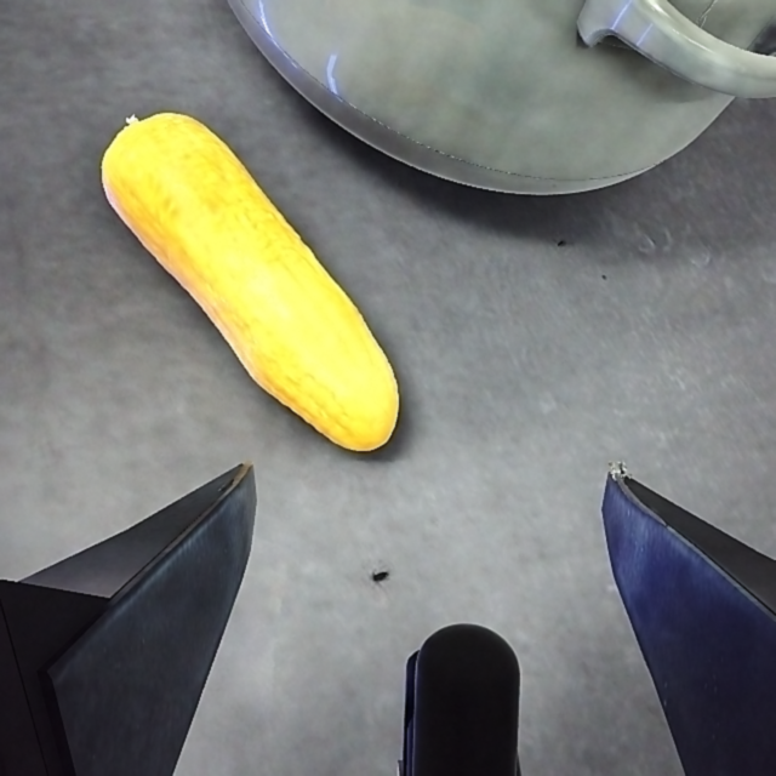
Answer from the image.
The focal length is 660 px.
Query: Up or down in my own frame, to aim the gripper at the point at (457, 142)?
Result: Up.
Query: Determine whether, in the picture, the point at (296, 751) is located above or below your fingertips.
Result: Below.
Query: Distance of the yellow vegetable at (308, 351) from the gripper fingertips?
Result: 7.7 cm.
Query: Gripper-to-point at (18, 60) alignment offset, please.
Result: Left: 14.9 cm and up: 8.9 cm.
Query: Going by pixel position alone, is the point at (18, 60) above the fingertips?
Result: Yes.
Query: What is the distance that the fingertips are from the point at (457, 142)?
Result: 14.3 cm.
